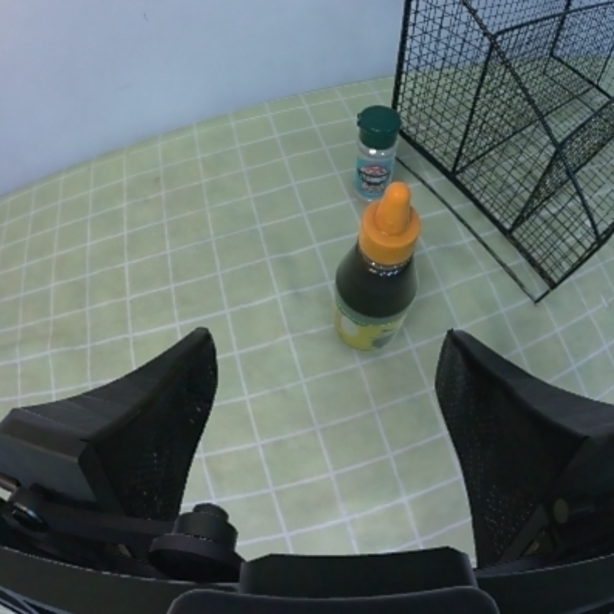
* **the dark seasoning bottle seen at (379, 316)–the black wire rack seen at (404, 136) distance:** 21 cm
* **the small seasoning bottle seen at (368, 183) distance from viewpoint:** 34 cm
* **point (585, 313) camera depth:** 32 cm
